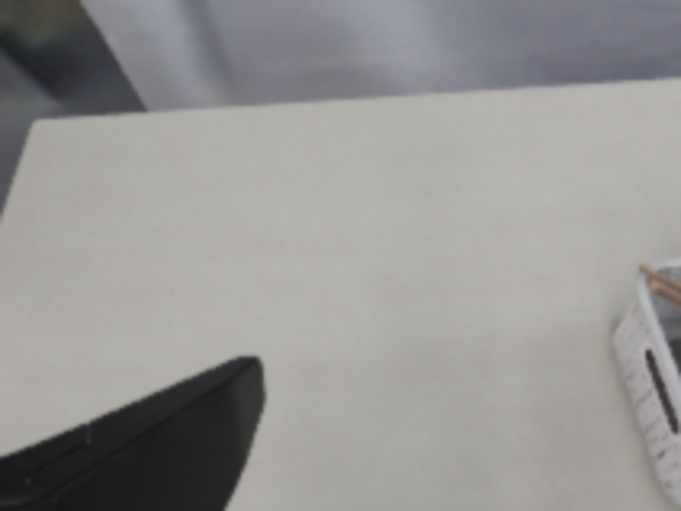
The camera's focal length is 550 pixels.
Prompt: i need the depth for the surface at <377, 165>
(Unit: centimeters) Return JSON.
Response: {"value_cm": 50.8}

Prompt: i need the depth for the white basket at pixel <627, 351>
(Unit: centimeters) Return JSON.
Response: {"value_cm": 35.7}

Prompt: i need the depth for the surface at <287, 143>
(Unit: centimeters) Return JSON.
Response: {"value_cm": 53.7}

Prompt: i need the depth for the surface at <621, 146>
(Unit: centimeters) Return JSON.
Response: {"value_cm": 48.0}

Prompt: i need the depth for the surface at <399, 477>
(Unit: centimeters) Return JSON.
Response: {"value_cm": 36.7}

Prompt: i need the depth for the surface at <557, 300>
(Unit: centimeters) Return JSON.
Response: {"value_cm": 41.4}

